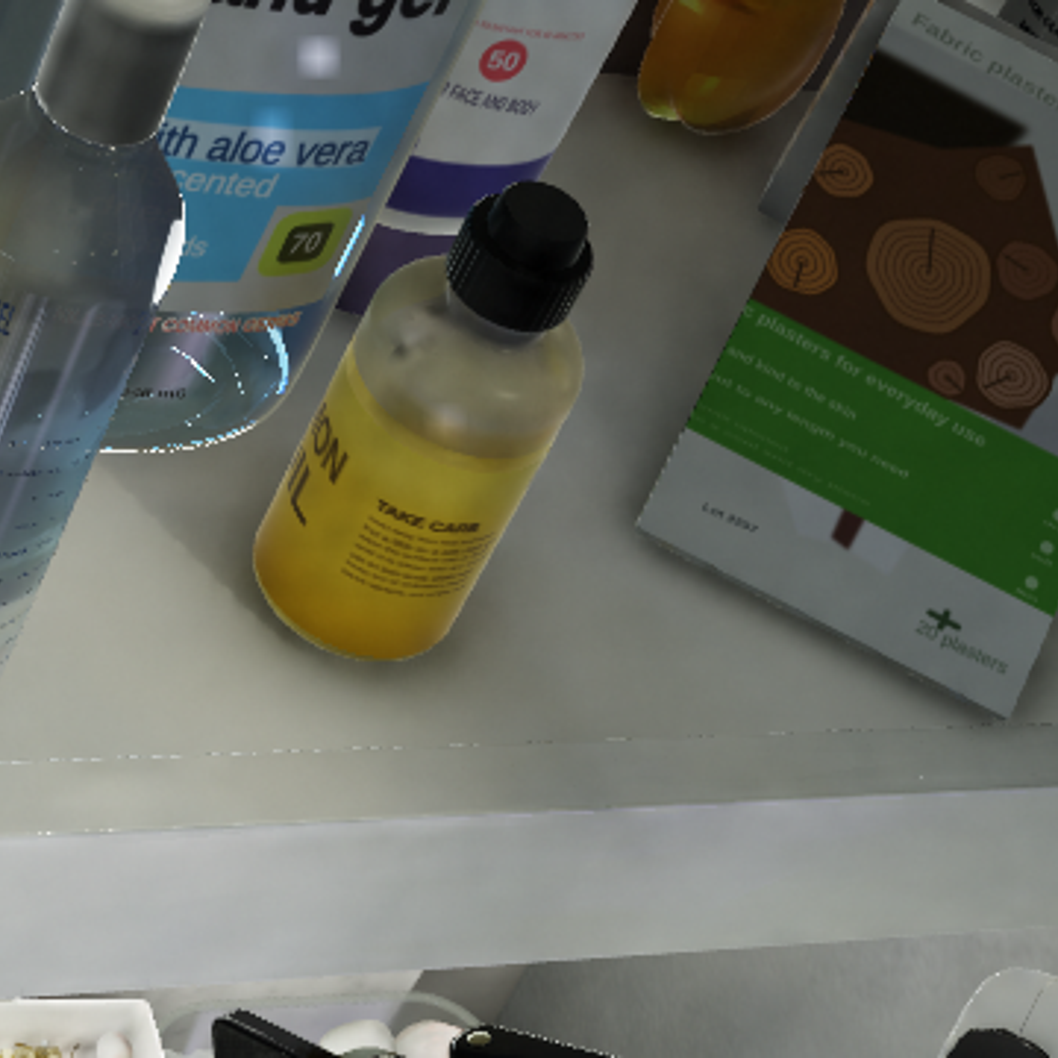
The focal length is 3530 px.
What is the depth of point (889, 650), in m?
0.81
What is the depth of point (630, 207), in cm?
90.4
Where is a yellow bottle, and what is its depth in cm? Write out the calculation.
Position in the image: (342, 545)
Endpoints: (314, 416), (510, 519)
Span in the image = √((510 - 314)² + (519 - 416)²) = 221 px
True span ≈ 4.6 cm
Distance = focal length · true span / span in the image = 3530 · 4.6 / 221 = 73.5 cm
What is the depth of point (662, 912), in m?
0.79
